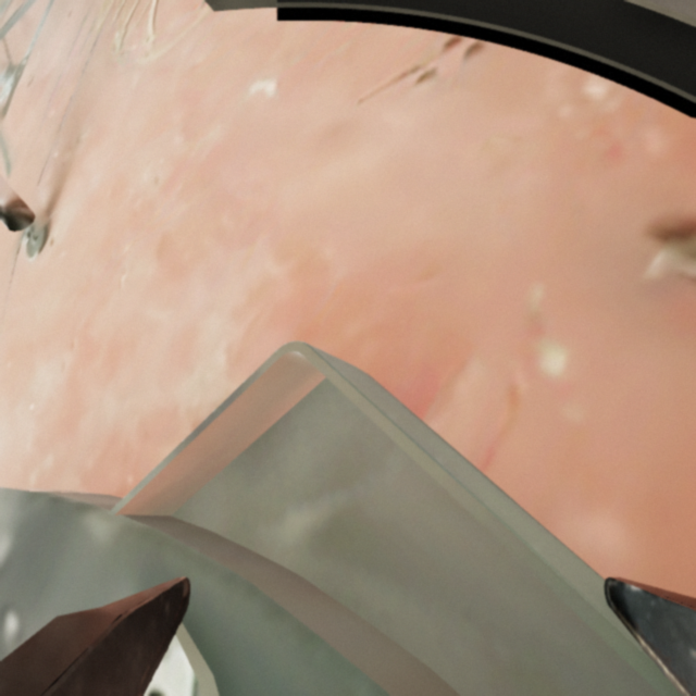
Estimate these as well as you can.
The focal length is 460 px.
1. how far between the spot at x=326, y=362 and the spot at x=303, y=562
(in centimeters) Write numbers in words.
Nine centimetres.
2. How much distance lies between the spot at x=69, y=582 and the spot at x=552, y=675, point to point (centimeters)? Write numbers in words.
Twenty-one centimetres.
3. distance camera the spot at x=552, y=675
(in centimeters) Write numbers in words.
Thirteen centimetres.
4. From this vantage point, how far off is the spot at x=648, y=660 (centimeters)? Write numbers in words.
Ten centimetres.
